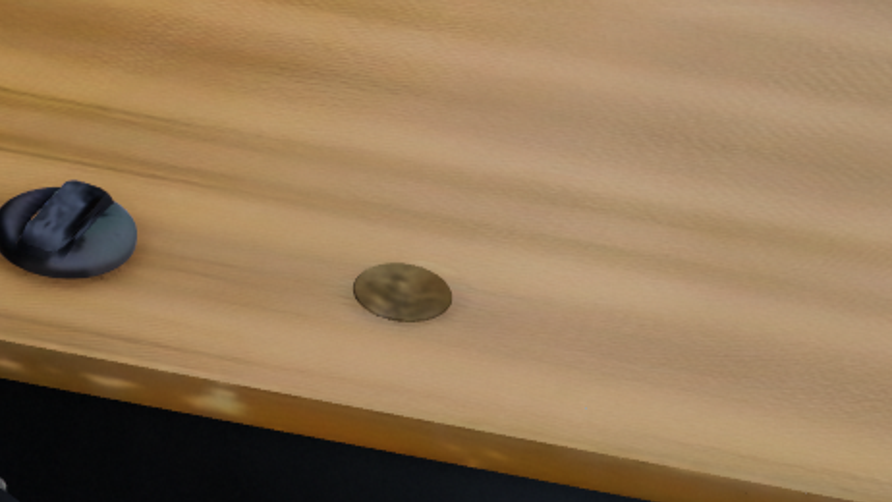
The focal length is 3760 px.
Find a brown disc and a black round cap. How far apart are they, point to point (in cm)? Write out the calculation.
Brown disc: at (433, 294), depth ~ 191.8 cm
Black round cap: at (99, 226), depth ~ 191.1 cm
Difference in the image plane ~ 17.3 cm
Depth difference = 191.8 - 191.1 = 0.7 cm
Distance = sqrt(difference in the image plane**2 + depth difference**2) = sqrt(17.3**2 + 0.7**2) = 17.3 cm
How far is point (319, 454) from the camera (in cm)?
188.1
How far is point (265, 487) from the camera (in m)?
1.898
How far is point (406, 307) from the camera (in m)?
1.905
